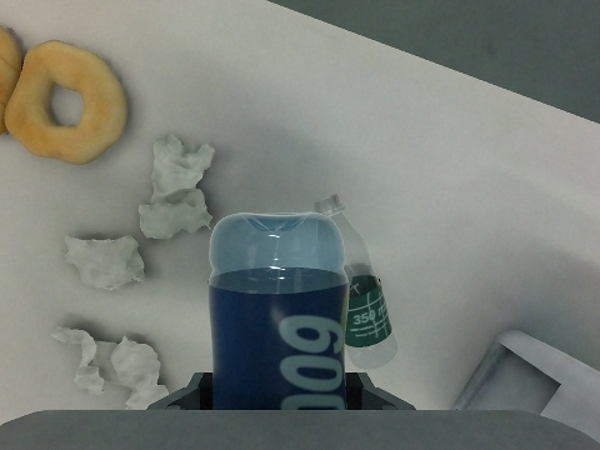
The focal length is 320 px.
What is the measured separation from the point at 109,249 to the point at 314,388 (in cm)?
25.4

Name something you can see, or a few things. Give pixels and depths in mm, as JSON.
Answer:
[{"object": "white crumpled tissue", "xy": [114, 265], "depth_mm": 303}, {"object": "plastic bottle", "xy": [258, 296], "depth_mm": 126}, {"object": "ring bread", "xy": [76, 149], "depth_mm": 277}]

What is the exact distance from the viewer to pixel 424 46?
1.077 metres

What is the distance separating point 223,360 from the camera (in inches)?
5.33

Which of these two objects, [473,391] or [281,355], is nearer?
[281,355]

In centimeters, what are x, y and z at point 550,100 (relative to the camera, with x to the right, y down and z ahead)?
(85.3, -42.7, 116.7)

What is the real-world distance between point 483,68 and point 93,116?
1230 mm

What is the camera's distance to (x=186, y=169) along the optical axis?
0.991 ft

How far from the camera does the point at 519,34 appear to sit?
1.116m

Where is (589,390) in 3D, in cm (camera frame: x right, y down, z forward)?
(24.5, 14.2, 29.3)

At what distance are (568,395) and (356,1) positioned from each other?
1121 millimetres

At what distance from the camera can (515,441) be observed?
0.106m

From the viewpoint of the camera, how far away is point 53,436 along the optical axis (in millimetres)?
98

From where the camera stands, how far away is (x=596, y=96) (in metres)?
1.189

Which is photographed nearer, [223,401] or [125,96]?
[223,401]

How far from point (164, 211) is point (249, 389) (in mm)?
227

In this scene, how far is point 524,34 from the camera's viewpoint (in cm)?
111.8

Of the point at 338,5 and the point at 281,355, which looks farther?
the point at 338,5
